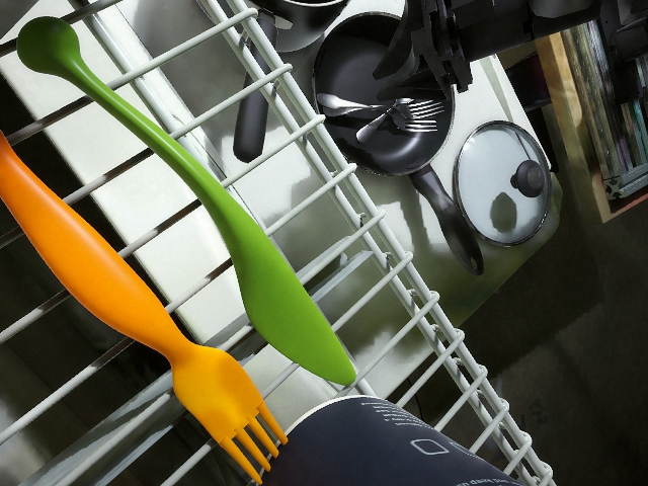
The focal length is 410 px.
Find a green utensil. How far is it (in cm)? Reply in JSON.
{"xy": [282, 290], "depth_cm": 16.1}
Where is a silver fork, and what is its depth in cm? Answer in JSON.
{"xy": [403, 109], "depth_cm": 55.1}
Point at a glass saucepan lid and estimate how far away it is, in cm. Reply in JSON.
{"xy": [505, 168], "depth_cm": 59.6}
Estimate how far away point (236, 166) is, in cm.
47.3
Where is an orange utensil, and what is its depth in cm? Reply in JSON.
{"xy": [57, 229], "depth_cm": 12.9}
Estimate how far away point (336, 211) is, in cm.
52.1
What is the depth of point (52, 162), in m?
1.18
